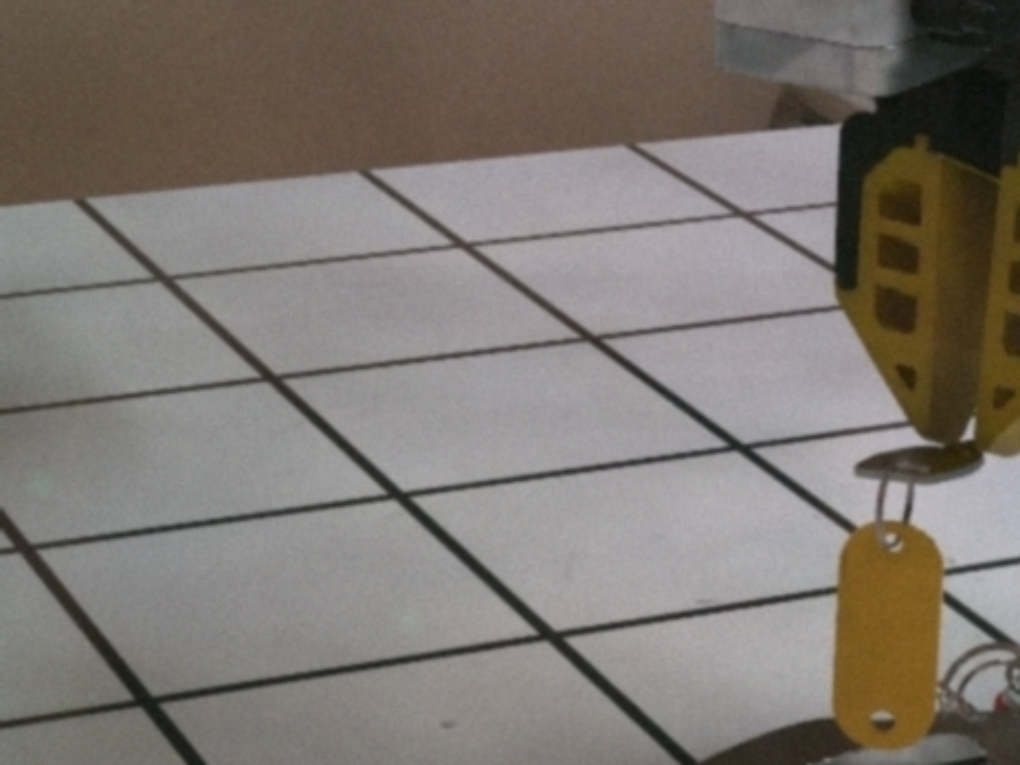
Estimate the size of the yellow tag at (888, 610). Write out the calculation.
Real span: about 5.0 cm
Opposite edges: (882, 749), (893, 521)
Span in pixels = sqrt((893 - 882)^2 + (749 - 521)^2) = 228 px
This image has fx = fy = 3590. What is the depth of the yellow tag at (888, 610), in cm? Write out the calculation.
Distance = focal length * real span / span in pixels = 3590 * 5.0 / 228 = 78.7 cm
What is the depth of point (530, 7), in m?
1.33
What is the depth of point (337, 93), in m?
1.31
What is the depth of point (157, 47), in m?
1.28
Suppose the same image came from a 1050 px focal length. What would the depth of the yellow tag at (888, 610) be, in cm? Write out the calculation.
Distance = focal length * real span / span in pixels = 1050 * 5.0 / 228 = 23.0 cm
